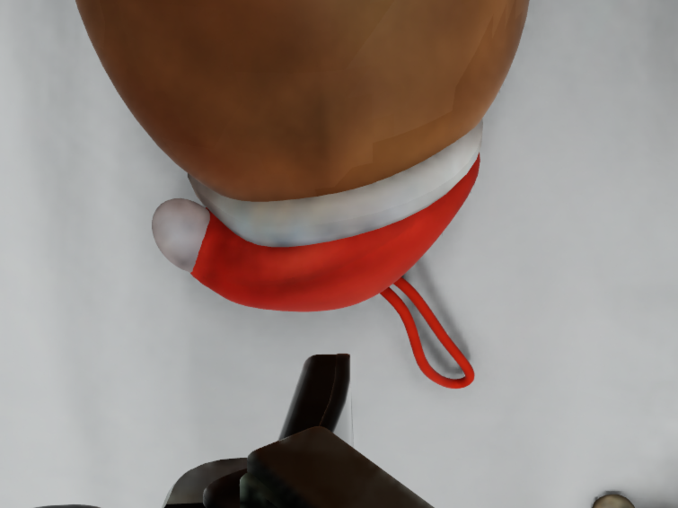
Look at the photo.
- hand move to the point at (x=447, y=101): left by 29mm / up by 32mm / forward by 63mm
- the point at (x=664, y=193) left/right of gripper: right
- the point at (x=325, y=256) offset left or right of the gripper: left by 56mm
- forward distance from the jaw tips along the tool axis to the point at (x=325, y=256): 67mm
